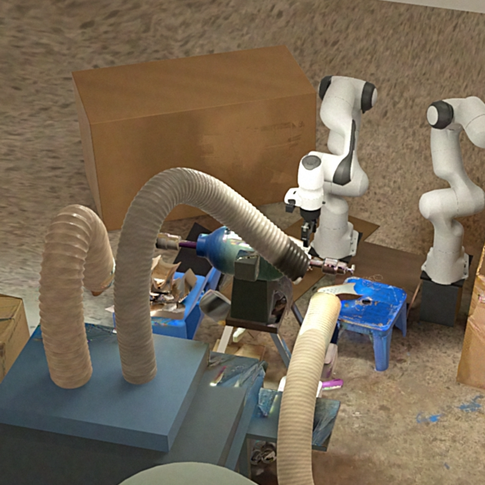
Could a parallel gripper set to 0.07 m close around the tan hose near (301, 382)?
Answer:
no
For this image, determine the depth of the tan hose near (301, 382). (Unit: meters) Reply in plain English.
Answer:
That's 3.52 m.
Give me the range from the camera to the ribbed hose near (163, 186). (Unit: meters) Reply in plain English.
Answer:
3.25 m from the camera.
